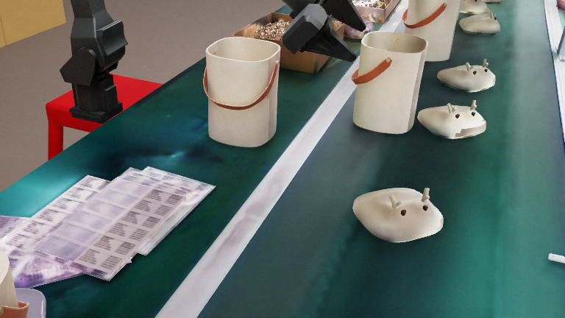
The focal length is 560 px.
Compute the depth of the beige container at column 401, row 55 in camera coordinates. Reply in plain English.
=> Roughly 0.861 metres.
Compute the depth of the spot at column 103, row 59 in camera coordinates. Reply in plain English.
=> Roughly 0.860 metres.
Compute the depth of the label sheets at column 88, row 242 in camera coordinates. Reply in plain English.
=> Roughly 0.646 metres.
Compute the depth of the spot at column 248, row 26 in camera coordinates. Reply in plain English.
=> Roughly 1.257 metres.
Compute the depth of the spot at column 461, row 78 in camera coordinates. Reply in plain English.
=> Roughly 1.100 metres.
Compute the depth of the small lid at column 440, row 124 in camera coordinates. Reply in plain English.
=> Roughly 0.921 metres.
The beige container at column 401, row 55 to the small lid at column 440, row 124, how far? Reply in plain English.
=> It's about 0.143 metres.
